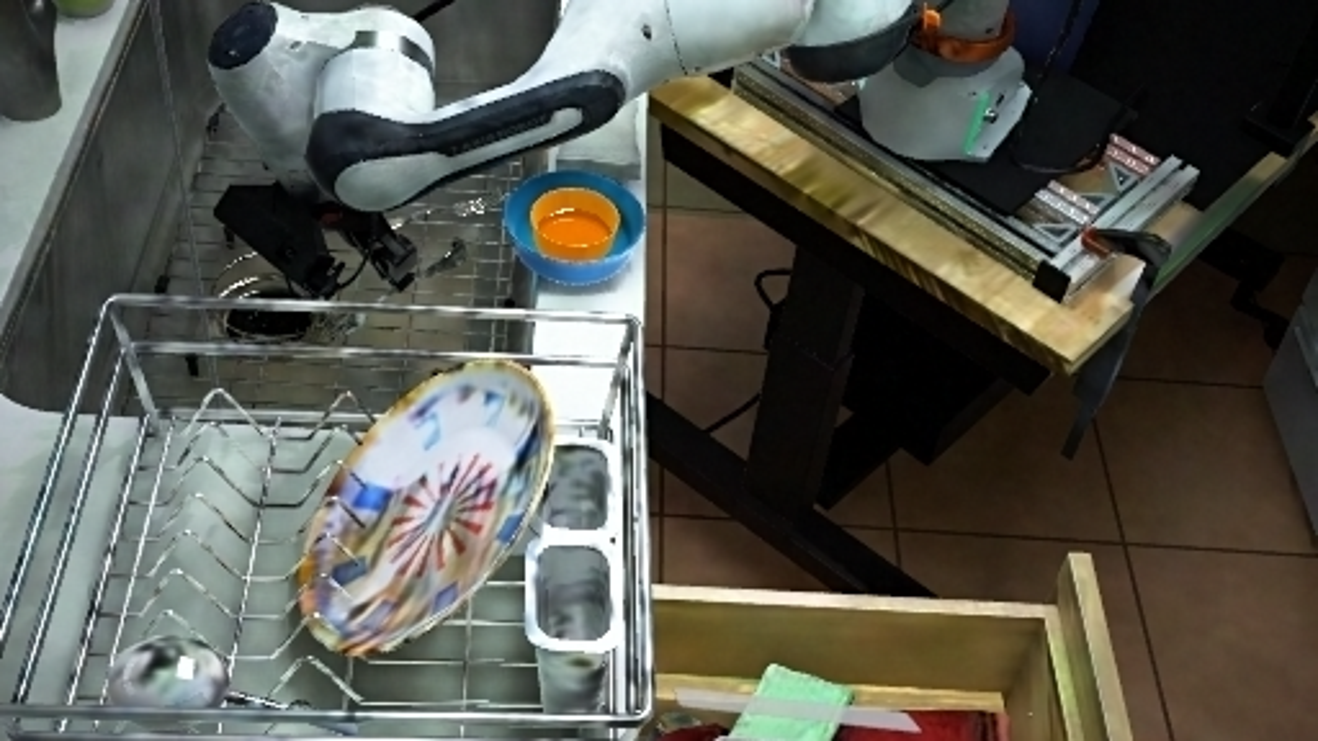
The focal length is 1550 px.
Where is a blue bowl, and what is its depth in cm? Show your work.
Pixel: (624, 196)
Opposite edges: (507, 226), (642, 226)
Span in the image = 642 - 507 = 135 px
Physical span ~ 11.4 cm
Distance from the camera = focal length * physical span / span in the image = 1550 * 11.4 / 135 = 130.9 cm
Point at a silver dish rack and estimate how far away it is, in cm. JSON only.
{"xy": [629, 613], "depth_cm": 97.4}
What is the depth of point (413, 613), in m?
0.966
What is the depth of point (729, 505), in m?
2.148
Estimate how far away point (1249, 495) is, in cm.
244.3
